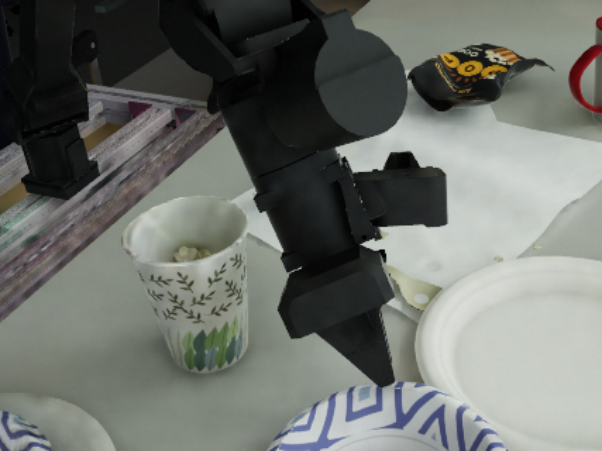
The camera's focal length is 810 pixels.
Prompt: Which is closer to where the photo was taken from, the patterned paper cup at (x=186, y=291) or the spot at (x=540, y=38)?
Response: The patterned paper cup at (x=186, y=291)

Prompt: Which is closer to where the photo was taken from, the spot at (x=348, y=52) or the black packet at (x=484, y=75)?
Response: The spot at (x=348, y=52)

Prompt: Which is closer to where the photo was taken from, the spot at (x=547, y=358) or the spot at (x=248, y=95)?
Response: The spot at (x=248, y=95)

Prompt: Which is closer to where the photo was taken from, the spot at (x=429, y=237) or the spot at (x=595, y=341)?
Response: The spot at (x=595, y=341)

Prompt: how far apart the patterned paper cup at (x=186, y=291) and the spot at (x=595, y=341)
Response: About 30.8 cm

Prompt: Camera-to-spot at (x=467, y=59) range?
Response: About 96.4 cm

